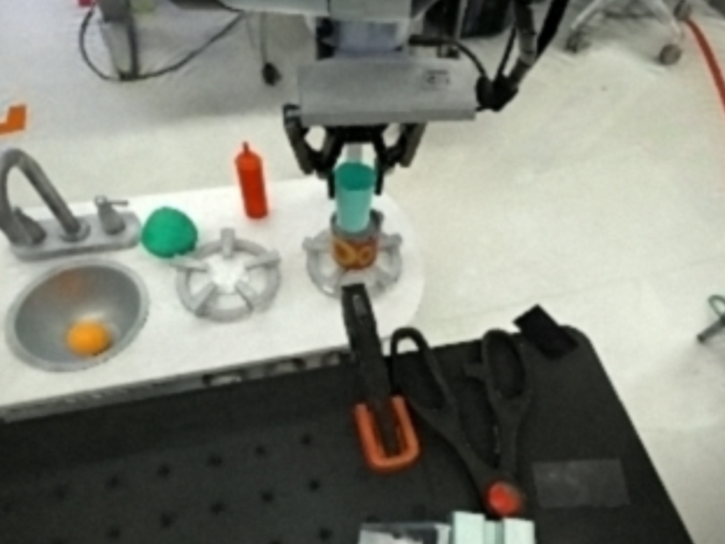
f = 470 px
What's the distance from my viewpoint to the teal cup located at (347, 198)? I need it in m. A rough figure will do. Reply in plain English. It's roughly 0.54 metres from the lens.
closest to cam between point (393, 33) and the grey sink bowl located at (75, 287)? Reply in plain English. Point (393, 33), I think.
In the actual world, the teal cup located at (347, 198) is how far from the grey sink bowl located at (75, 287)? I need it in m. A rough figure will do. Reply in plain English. Looks like 0.40 metres.
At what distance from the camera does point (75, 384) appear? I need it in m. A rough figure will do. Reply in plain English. It's roughly 0.54 metres from the lens.
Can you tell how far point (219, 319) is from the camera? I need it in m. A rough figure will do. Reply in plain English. The depth is 0.60 metres.
